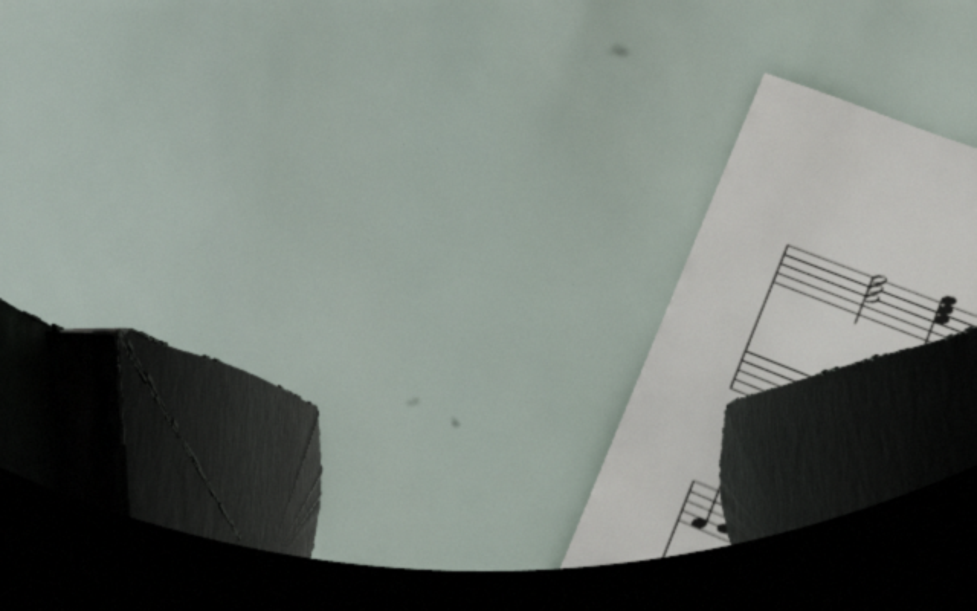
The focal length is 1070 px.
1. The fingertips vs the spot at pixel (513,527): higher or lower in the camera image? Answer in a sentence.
In the camera image, the fingertips appear higher than the spot at pixel (513,527).
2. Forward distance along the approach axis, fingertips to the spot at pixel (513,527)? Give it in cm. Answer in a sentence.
Looking down the gripper's axis, the fingertips are behind the spot at pixel (513,527) by 4.3 cm.
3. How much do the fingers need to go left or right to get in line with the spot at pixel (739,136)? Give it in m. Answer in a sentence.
Centering the tool tip on the spot at pixel (739,136) calls for a sideways translation of 0.041 m to the right.
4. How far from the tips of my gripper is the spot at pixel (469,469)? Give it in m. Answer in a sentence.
The straight-line distance between the gripper tips and the spot at pixel (469,469) is 0.076 m.
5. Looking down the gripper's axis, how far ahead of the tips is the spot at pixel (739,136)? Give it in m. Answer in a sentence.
The remaining forward travel before the fingers are even with the spot at pixel (739,136) is 0.085 m.
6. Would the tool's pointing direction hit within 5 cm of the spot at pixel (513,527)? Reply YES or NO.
NO
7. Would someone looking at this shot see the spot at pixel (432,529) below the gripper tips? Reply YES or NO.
YES.
